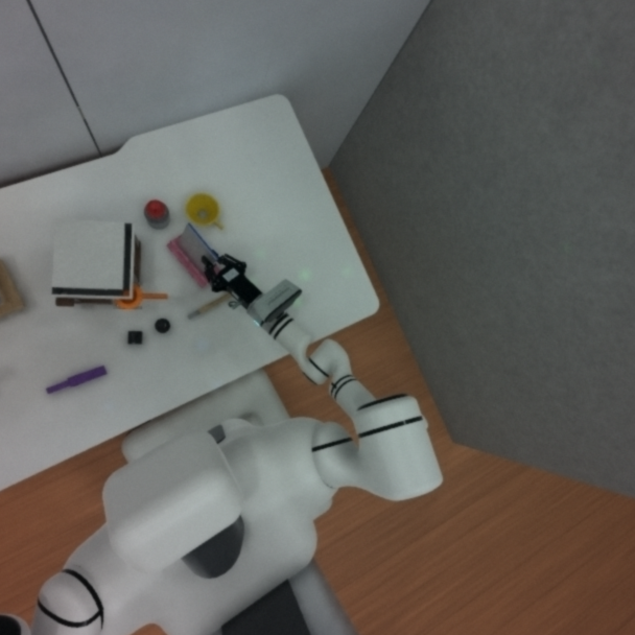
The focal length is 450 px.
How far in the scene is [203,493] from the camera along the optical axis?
1.329 ft

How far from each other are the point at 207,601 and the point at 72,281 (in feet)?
1.994

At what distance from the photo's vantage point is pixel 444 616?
187.8cm

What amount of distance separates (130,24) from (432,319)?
1.288 metres

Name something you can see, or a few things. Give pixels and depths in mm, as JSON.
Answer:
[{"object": "thin square panel", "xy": [195, 245], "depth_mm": 970}, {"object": "rack", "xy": [195, 274], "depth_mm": 1034}, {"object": "funnel", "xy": [200, 202], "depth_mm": 1030}]

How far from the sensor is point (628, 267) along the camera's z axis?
0.901m

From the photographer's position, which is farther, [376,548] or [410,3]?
[376,548]

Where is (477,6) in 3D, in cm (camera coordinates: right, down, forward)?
(34.1, -66.0, 96.7)

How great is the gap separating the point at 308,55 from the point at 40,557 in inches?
69.22

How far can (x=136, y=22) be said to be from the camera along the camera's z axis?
72.9 cm

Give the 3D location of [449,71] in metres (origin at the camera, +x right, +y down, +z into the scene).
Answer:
(0.323, -0.602, 1.113)

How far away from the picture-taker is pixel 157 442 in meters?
1.384

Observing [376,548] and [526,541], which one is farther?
[526,541]

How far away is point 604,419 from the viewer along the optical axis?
1.122m

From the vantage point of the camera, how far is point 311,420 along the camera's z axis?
0.602 metres

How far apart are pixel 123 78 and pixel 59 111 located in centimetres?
13.7

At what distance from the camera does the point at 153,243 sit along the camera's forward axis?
1.026m

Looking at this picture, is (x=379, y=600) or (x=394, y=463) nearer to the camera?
(x=394, y=463)
